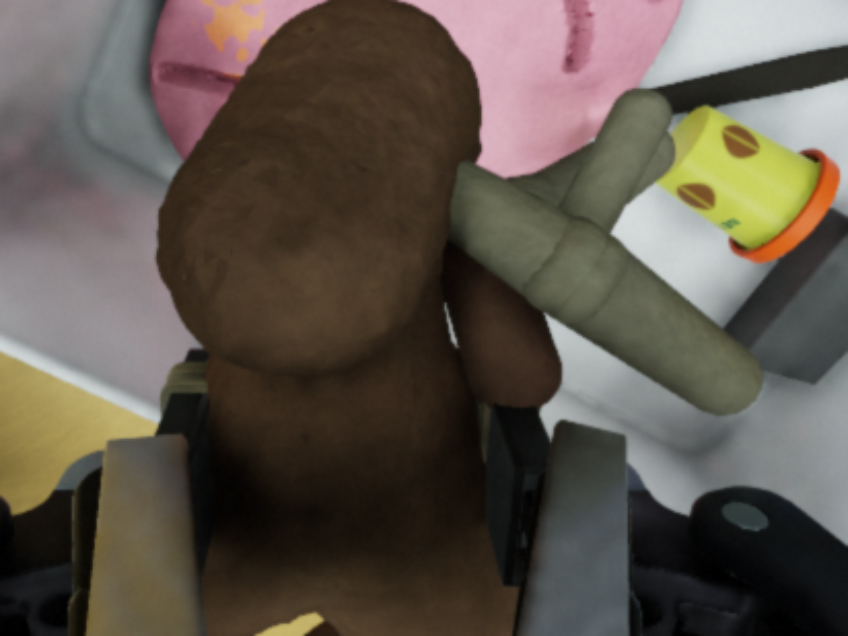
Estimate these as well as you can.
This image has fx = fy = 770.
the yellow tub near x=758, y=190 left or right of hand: right
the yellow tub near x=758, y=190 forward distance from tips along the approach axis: 17 cm
